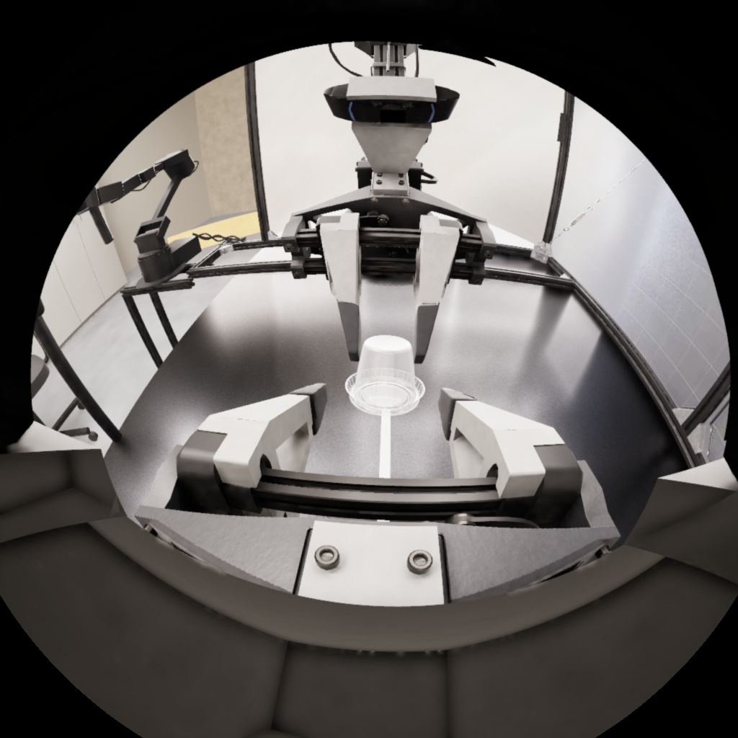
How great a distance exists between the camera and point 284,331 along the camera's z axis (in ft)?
1.37

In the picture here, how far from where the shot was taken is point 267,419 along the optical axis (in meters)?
0.10

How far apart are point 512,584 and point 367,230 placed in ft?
0.67

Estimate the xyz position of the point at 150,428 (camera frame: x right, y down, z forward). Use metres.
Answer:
(-0.260, 0.071, 0.284)

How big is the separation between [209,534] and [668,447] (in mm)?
470

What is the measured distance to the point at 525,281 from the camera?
1.769ft

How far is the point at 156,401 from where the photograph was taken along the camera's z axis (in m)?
0.32

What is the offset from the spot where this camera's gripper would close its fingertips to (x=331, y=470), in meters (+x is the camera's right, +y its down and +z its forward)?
(-0.042, 0.079, 0.087)

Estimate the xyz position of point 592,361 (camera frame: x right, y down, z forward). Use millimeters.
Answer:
(339, -11, 363)

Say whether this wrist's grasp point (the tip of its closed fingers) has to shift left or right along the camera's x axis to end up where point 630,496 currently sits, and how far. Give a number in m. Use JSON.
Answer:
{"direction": "right", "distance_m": 0.265}

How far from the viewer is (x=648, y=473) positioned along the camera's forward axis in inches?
8.66

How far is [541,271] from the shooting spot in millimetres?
603

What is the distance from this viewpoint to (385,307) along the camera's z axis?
461 mm

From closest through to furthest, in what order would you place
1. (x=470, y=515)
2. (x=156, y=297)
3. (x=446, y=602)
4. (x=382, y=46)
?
(x=446, y=602) < (x=470, y=515) < (x=382, y=46) < (x=156, y=297)

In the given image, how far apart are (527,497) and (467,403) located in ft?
0.19

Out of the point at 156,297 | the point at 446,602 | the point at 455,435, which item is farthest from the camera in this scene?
the point at 156,297

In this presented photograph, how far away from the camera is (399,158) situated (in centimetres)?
18.1

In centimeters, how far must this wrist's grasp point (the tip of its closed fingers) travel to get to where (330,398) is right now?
16.1

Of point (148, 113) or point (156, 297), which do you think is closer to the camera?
point (148, 113)

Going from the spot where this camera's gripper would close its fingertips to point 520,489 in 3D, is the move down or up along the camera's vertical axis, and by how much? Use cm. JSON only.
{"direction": "down", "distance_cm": 2.3}

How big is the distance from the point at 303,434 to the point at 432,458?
0.16 meters

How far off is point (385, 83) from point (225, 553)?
0.787 feet

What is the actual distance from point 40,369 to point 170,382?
4.271 feet

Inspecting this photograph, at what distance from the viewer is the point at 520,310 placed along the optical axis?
463 mm

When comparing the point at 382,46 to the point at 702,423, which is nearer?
the point at 702,423

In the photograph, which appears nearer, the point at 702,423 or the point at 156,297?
the point at 702,423

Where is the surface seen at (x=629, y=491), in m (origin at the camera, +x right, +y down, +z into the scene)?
(0.275, 0.130, 0.211)
